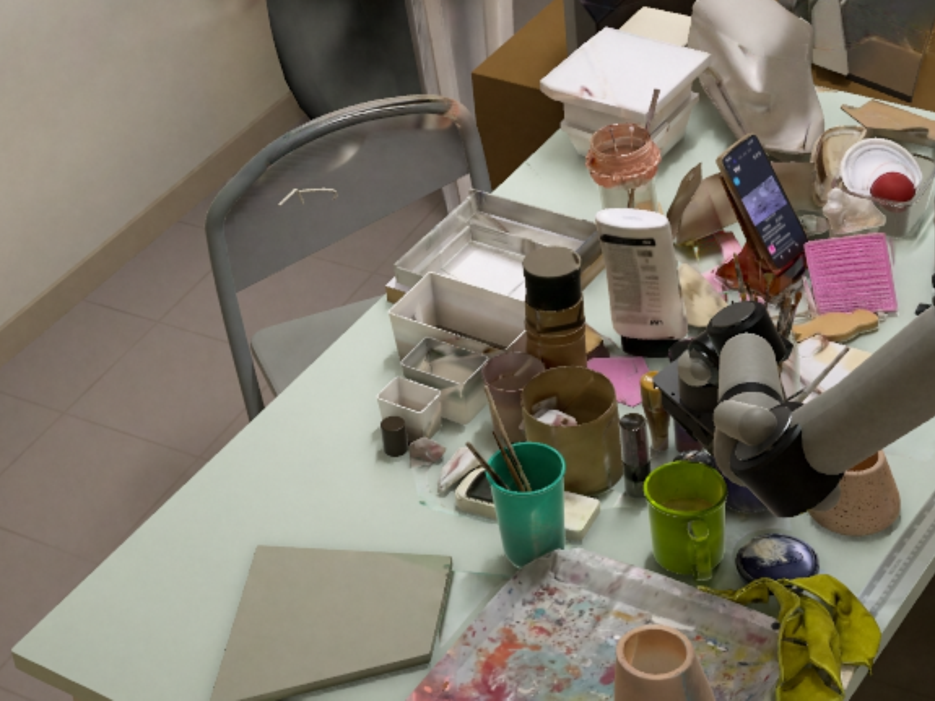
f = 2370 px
As for the flat grey slab and the white box lid at (608, 78), the farther away is the white box lid.
A grasp on the large white bottle at (625, 231) requires a jaw opening of about 0.09 metres.
The large white bottle at (625, 231) sits 2.82 metres from the camera.
